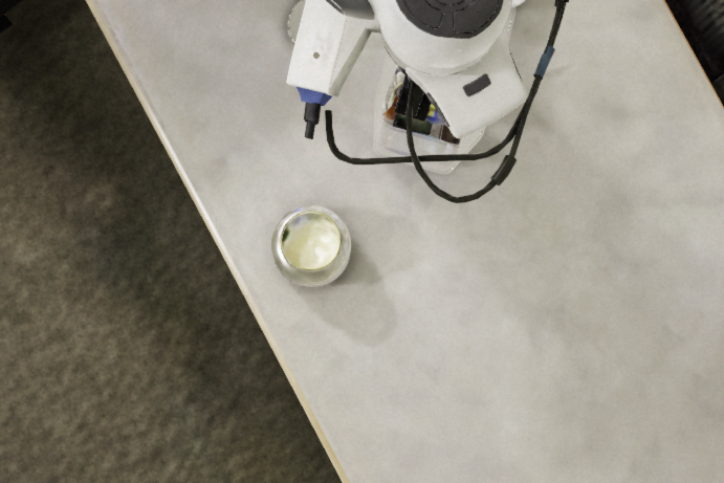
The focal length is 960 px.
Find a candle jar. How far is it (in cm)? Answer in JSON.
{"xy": [313, 240], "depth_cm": 95.0}
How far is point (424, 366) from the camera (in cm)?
99.5
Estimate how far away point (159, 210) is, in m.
1.429
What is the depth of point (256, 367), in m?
1.420
